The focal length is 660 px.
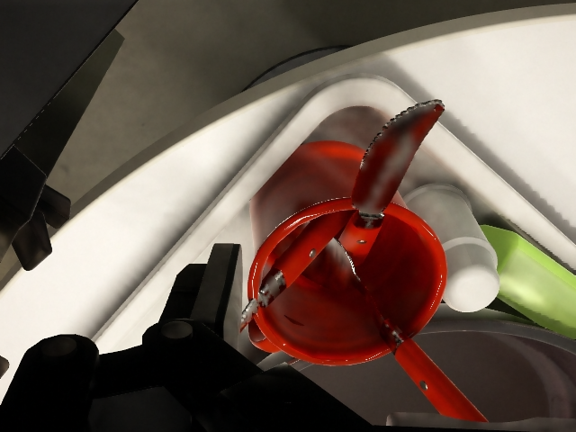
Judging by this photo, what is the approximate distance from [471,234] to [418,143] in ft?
0.45

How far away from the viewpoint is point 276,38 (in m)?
1.05

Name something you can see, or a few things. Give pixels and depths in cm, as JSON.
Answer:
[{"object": "fork", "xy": [314, 234], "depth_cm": 31.5}, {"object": "red handled knife", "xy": [408, 125], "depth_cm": 19.2}, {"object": "red spoon", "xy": [433, 381], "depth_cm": 29.3}]

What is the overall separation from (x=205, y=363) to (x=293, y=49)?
3.292 ft

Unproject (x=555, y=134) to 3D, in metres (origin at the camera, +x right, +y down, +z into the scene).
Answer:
(0.148, -0.045, 0.365)

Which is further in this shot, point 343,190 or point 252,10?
point 252,10

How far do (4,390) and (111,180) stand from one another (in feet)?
0.53

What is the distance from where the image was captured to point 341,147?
13.38 inches

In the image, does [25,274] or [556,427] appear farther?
[25,274]

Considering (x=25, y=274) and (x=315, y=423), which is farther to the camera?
(x=25, y=274)

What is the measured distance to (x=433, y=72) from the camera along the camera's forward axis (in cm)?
34.0

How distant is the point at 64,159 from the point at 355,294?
880 millimetres

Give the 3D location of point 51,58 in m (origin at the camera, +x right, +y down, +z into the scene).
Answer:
(-0.060, -0.040, 0.166)

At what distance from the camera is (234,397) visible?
0.298 ft

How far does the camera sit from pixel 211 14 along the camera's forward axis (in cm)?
102.6

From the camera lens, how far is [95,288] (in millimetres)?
384

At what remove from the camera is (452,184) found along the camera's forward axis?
36.7 cm

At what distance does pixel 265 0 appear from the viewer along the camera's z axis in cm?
102.4
